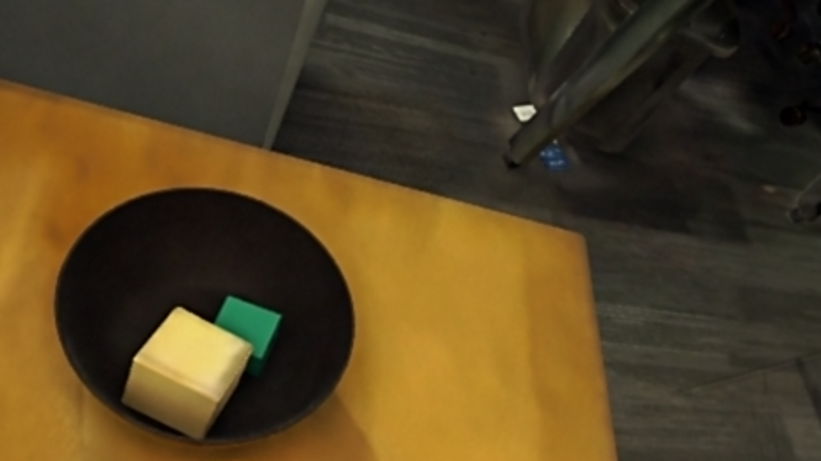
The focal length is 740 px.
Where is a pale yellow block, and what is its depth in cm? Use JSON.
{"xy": [165, 377], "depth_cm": 41.5}
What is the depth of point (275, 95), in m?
0.94
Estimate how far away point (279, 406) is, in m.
0.48
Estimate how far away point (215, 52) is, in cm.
90.2
